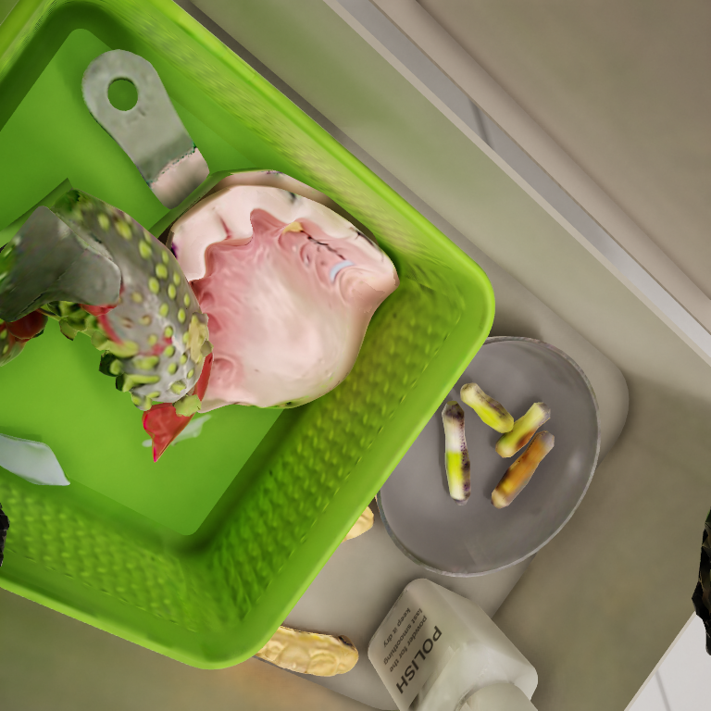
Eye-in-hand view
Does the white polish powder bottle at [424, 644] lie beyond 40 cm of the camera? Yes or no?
no

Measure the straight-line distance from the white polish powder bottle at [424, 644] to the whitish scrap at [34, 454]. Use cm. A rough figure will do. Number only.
15

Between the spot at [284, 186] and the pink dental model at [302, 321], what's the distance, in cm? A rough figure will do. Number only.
4

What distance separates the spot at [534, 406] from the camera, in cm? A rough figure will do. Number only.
30

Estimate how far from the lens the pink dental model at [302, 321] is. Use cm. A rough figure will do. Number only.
23

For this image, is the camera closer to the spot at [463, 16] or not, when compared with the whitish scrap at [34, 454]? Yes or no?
yes

